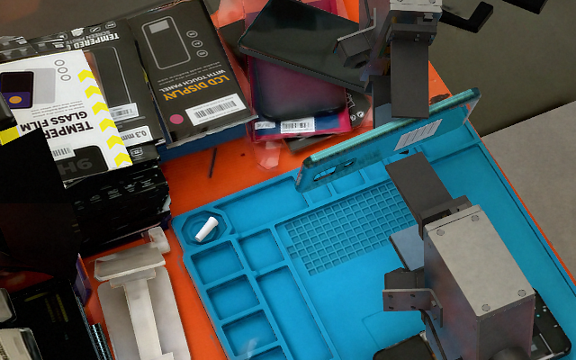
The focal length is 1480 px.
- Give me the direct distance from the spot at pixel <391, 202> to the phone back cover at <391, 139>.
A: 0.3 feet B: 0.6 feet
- B
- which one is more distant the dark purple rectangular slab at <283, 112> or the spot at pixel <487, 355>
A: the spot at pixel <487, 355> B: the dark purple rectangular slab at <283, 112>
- B
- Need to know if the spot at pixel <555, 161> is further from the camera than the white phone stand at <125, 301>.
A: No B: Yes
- B
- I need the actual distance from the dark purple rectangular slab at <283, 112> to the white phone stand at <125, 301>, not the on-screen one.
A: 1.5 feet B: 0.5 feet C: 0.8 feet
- C
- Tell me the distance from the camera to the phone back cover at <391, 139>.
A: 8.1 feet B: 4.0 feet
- B
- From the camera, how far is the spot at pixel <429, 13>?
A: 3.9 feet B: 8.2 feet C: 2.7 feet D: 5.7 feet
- A
